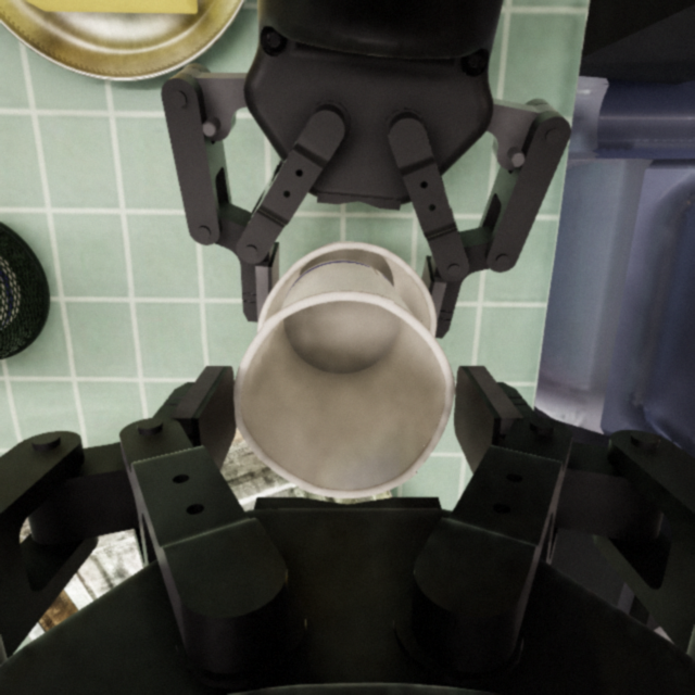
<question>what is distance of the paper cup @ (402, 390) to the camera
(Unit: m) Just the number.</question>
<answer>0.199</answer>
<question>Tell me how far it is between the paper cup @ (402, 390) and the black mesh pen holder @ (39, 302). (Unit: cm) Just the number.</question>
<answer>21.1</answer>
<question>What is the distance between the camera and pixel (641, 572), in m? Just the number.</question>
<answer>0.098</answer>
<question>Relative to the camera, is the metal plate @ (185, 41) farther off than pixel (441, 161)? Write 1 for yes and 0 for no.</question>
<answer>1</answer>
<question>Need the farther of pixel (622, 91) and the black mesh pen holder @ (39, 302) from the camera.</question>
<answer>pixel (622, 91)</answer>
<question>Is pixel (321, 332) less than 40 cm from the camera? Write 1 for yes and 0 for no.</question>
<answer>1</answer>
